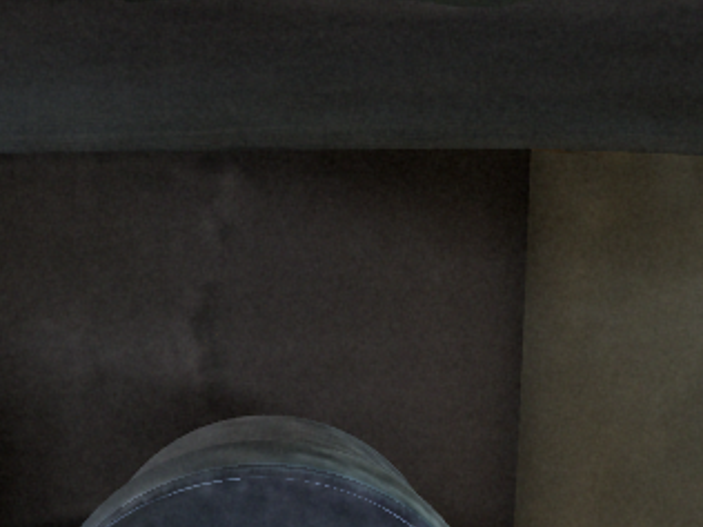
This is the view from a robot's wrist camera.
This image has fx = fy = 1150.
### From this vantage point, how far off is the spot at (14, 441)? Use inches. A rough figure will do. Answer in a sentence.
Looking through the camera, the spot at (14, 441) is about 7 inches away.

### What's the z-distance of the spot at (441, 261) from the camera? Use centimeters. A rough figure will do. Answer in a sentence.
Seen from the camera, the spot at (441, 261) lies at a depth of 20 centimeters.

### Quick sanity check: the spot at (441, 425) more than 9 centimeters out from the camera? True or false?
True.

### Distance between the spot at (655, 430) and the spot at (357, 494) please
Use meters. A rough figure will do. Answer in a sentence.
Between the spot at (655, 430) and the spot at (357, 494), the distance is 0.06 meters.

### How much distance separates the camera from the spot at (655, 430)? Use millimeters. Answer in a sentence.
Measured from the camera, the spot at (655, 430) is 169 millimeters away.

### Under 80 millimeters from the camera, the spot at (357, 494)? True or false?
False.

